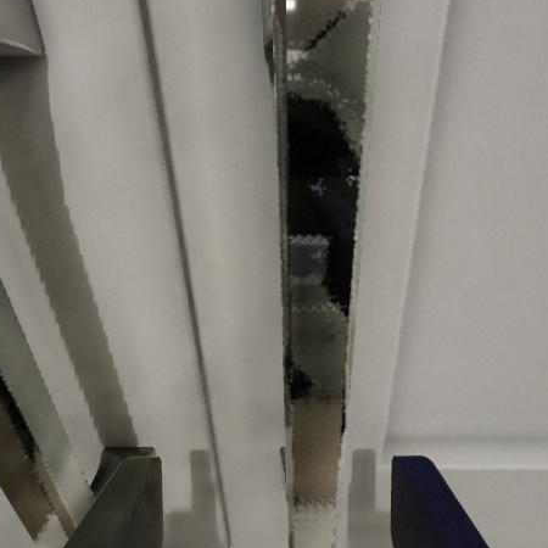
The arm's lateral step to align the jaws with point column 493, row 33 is 1.9 in right.
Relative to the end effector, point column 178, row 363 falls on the left.
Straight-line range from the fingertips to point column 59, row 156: 3.4 in.
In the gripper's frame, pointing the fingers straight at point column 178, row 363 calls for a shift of 1.2 in left and 0.6 in up.
